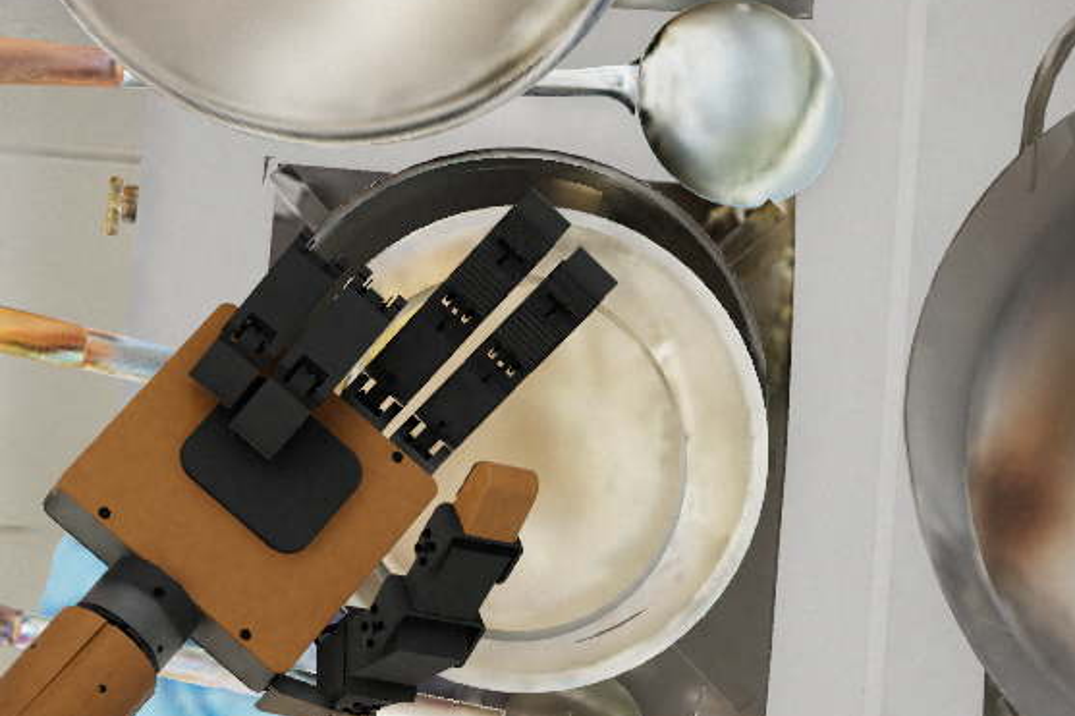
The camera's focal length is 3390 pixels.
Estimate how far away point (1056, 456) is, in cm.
169.8
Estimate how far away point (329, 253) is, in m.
1.798
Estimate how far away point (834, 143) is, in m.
1.910
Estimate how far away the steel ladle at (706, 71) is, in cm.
198.5
